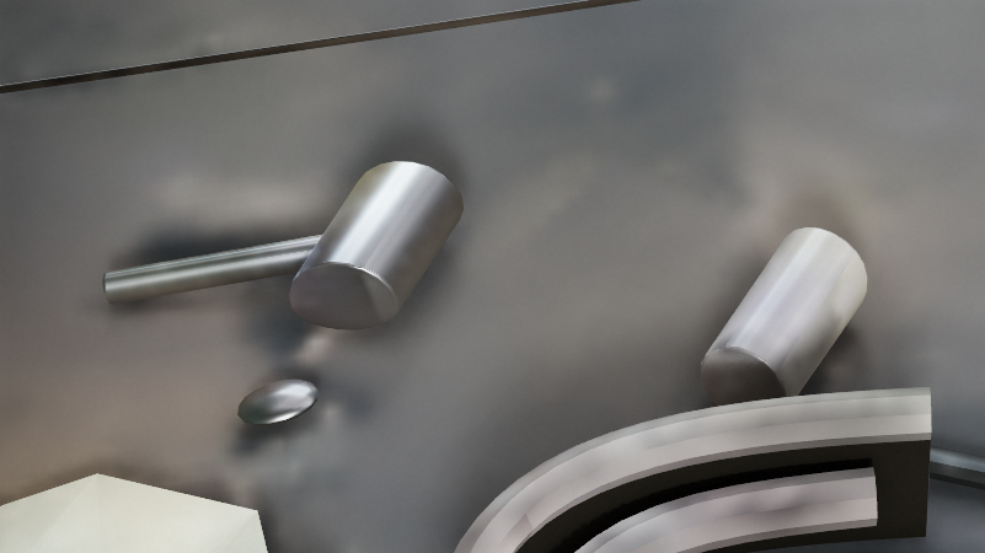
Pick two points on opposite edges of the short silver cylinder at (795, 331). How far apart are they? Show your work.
Real size ≈ 1.8 cm
Endpoints: (744, 297), (826, 353)
Size in the image = sqrt((826 - 744)^2 + (353 - 297)^2) = 99 px
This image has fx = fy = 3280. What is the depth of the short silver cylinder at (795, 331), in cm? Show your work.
Distance = focal length * real size / size in the image = 3280 * 1.8 / 99 = 59.6 cm
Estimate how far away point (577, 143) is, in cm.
66.3
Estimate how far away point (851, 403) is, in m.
0.557
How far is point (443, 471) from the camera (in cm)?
60.2
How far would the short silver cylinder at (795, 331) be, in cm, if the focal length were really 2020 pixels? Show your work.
Distance = focal length * real size / size in the image = 2020 * 1.8 / 99 = 36.7 cm
